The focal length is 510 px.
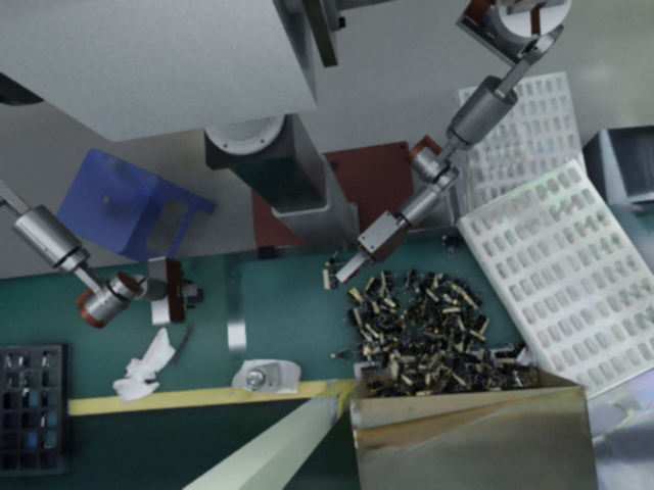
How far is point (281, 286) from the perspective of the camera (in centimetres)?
132.4

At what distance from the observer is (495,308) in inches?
48.37

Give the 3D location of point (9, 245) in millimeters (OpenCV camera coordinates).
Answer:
(-1449, 2, 2325)

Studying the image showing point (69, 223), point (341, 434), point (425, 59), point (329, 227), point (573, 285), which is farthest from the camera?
point (425, 59)

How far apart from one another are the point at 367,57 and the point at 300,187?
4.497 feet

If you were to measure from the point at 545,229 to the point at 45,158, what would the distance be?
2.203 metres

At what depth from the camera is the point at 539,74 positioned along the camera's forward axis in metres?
2.057

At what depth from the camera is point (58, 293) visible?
4.676 ft

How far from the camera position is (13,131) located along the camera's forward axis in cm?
242.5

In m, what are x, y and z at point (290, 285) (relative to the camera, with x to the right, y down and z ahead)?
(-0.094, 0.105, 1.321)

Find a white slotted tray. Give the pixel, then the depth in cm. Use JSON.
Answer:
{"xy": [540, 284], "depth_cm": 118.6}

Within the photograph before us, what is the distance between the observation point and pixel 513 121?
1453mm

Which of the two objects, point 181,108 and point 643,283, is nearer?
point 181,108

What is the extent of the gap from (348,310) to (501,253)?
388 millimetres

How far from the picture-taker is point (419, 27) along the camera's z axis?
2.175 m

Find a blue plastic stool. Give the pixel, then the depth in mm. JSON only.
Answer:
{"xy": [133, 204], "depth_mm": 1761}

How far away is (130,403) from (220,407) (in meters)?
0.246

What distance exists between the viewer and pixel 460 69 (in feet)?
6.935
